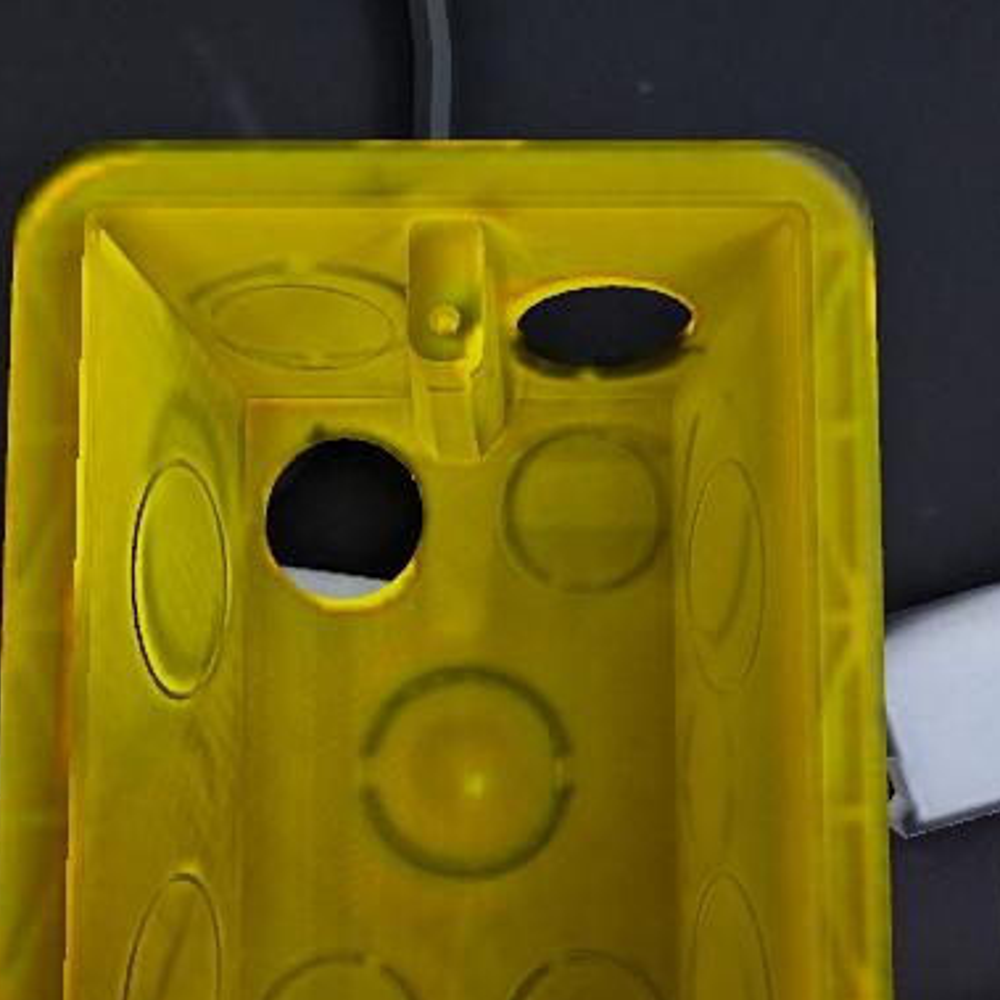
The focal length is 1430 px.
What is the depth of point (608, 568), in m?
0.165
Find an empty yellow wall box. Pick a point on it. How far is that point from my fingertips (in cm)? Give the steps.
Where the fingertips would meet: pixel (424, 860), depth ≈ 10.9 cm
Empty yellow wall box: pixel (560, 782), depth ≈ 16.2 cm
Ahead = object depth - fingertip depth = 16.2 - 10.9 = 5.3 cm
Right of the fingertips ≈ 1.2 cm
Down from the fingertips ≈ 0.3 cm
Total distance = √(ahead² + right² + down²) = √(5.3² + 1.2² + 0.3²) = 5.4 cm
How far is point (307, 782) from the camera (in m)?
0.162
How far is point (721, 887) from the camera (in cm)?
14.6
